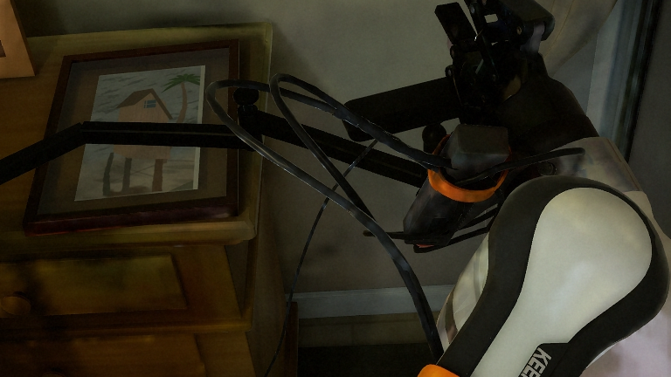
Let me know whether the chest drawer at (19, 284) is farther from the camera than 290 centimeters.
no
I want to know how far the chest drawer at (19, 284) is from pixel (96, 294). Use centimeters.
The distance from the chest drawer at (19, 284) to pixel (96, 294) is 12 centimeters.
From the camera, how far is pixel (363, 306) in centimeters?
The camera is separated from pixel (363, 306) by 212 centimeters.
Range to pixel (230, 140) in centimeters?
Pixel (230, 140) lies at roughly 102 centimeters from the camera.
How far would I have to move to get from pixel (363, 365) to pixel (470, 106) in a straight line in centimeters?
distance from pixel (363, 365) to pixel (470, 106) is roughly 141 centimeters
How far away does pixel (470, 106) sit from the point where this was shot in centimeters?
Pixel (470, 106) sits 72 centimeters from the camera.
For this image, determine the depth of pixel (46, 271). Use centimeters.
In camera coordinates, pixel (46, 271) has a depth of 132 centimeters.
